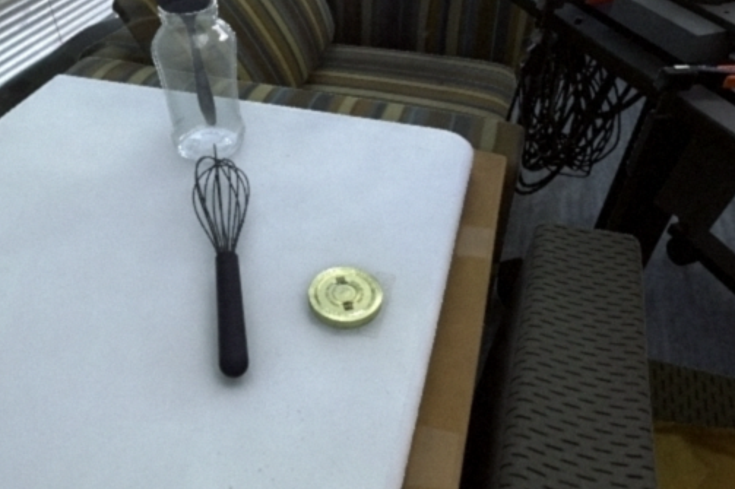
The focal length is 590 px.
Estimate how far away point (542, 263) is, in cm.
63.3
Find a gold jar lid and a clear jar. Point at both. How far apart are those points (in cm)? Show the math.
Gold jar lid: at (330, 289), depth: about 52.3 cm
Clear jar: at (206, 118), depth: about 64.9 cm
Gap across the image: about 21.9 cm
Depth gap = 64.9 - 52.3 = 12.6 cm
Distance = sqrt(gap across the image^2 + depth gap^2) = sqrt(21.9^2 + 12.6^2) = 25.3 cm
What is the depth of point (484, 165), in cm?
73.0
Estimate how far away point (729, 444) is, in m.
0.587
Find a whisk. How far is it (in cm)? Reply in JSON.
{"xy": [230, 358], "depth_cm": 45.7}
